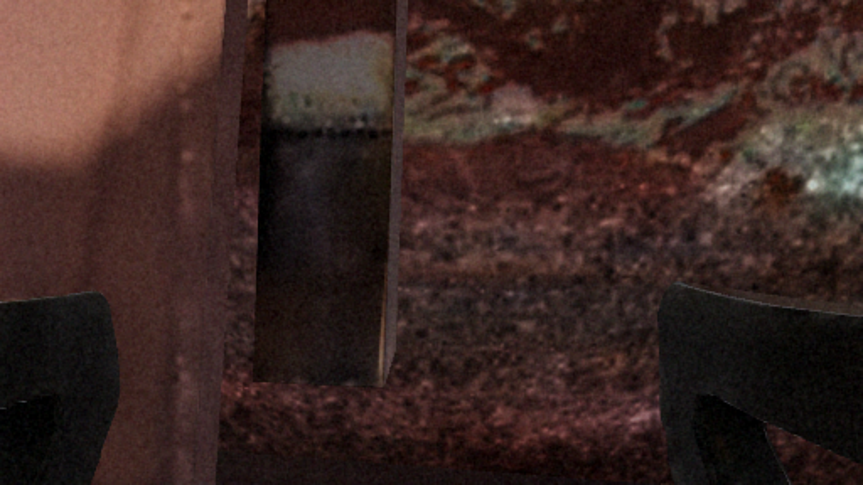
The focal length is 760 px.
Question: Where does the surface at (0, 204) sit, left or right, with respect to the gripper?
1) right
2) left
Answer: 2

Question: Where does the surface at (145, 169) sit, left or right, with respect to the gripper?
1) right
2) left
Answer: 2

Question: Where does the surface at (2, 71) sit, left or right, with respect to the gripper?
1) right
2) left
Answer: 2

Question: Still short of the surface at (145, 169) after the jaws advance 4 inches straight ahead?
1) No
2) Yes
Answer: 1

Question: How far forward along the approach axis does the surface at (2, 71) sit relative to the gripper's fingertips?
1) 0.9 inches
2) 2.3 inches
3) 1.4 inches
Answer: 2

Question: How much more must the gripper move forward for its fingers to be level with the surface at (0, 204)?
1) 4.2 inches
2) 8.9 inches
3) 2.0 inches
Answer: 3

